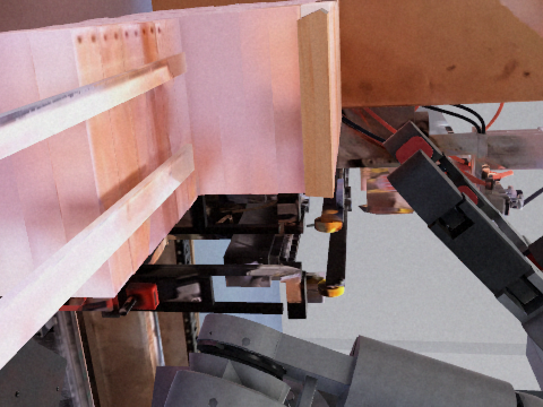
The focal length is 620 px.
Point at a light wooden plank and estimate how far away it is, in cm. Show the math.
Pixel: (318, 130)
Edge pixels: (312, 12), (321, 196)
Size in pixels = sqrt((321 - 312)^2 + (196 - 12)^2) = 184 px
Real size ≈ 18.0 cm
Distance from the camera = focal length * real size / size in pixels = 620 * 18.0 / 184 = 60.7 cm
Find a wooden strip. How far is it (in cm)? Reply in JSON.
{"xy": [16, 309], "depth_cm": 29.9}
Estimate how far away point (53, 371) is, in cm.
119.3
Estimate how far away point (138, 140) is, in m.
0.487
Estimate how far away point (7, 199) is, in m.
0.422
